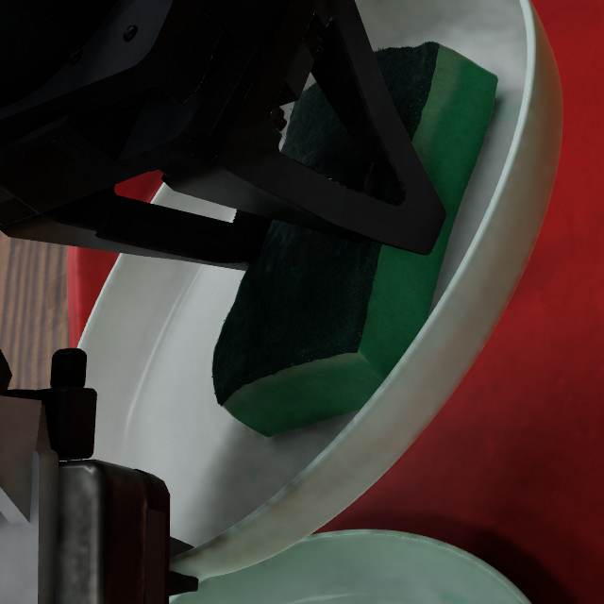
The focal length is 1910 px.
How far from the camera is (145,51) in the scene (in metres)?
0.375

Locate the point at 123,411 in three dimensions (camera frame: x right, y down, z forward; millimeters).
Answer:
(-51, 31, 544)

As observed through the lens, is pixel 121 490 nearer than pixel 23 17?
Yes

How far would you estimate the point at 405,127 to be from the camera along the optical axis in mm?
454

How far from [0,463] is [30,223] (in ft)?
0.426

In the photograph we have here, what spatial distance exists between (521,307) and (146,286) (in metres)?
0.116

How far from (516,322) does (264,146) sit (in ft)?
0.653

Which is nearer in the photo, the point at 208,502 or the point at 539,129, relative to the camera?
the point at 539,129

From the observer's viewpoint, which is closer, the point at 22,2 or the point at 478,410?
the point at 22,2

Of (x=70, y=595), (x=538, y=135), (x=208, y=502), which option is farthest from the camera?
(x=208, y=502)

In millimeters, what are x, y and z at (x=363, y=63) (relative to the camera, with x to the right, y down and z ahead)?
(14, -54, 435)

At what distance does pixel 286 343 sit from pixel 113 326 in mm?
127

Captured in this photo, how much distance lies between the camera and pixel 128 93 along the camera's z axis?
384mm

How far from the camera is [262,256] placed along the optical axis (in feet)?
1.557

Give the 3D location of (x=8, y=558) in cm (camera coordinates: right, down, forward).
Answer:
(-5.1, 4.5, 33.4)

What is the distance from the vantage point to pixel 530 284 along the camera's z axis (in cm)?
58.9

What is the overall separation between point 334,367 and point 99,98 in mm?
88

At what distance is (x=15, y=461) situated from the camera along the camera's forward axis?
0.330 meters

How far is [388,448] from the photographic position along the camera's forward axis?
1.368ft

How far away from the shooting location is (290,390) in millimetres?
451

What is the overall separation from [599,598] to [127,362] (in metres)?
0.151

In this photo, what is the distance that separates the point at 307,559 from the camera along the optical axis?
55.7 centimetres

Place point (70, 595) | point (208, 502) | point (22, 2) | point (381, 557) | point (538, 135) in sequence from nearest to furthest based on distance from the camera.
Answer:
1. point (70, 595)
2. point (22, 2)
3. point (538, 135)
4. point (208, 502)
5. point (381, 557)
